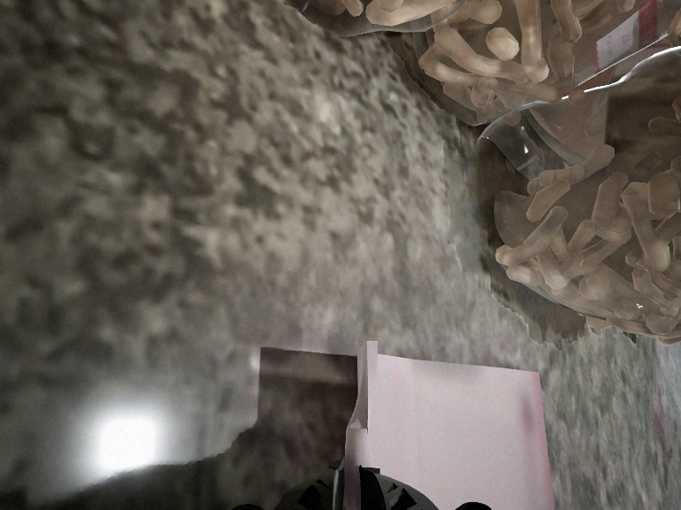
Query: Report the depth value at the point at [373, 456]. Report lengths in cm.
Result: 23.6 cm.
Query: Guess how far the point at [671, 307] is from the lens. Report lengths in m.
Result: 0.343 m.
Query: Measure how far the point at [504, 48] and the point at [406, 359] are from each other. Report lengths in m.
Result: 0.215 m.
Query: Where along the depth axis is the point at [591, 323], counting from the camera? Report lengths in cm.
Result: 41.4 cm.
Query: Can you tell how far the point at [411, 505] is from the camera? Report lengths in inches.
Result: 5.9 in.
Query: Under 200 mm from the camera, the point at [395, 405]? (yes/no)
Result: No.
